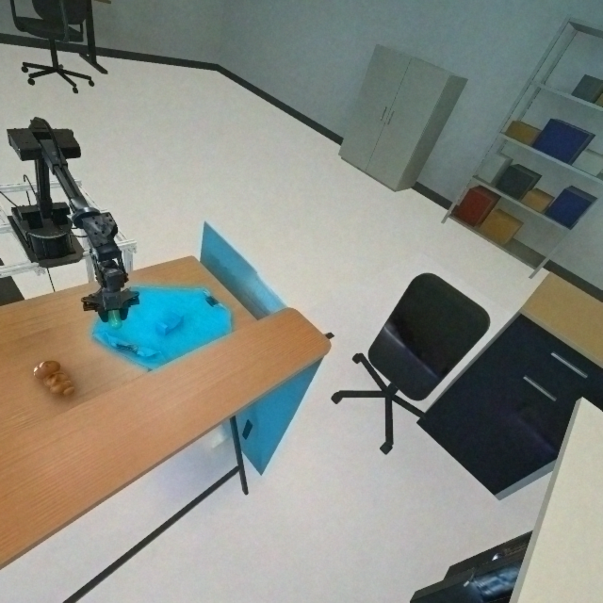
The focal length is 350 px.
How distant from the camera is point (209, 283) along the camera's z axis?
99.3 centimetres

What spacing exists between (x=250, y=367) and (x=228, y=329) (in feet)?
0.813

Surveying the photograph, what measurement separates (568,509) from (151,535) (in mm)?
1086

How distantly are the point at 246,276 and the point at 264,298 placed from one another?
0.287 ft

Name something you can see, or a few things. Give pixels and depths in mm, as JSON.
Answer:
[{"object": "blue block", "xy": [172, 320], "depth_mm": 839}]

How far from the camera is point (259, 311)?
103.1 centimetres

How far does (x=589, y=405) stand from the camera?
3.487ft

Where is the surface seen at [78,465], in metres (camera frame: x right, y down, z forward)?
(-0.297, 0.219, 0.467)

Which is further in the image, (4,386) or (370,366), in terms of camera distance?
(370,366)

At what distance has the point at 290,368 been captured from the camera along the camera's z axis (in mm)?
684

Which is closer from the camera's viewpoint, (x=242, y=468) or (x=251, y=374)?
(x=251, y=374)

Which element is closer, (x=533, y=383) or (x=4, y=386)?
(x=4, y=386)

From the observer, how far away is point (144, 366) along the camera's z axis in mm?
742

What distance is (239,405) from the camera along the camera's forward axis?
597mm

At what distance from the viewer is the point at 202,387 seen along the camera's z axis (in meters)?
0.601

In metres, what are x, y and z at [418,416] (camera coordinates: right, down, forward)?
(0.567, 0.558, 1.697)

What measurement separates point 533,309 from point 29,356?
1464mm

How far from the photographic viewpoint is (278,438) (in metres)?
1.187
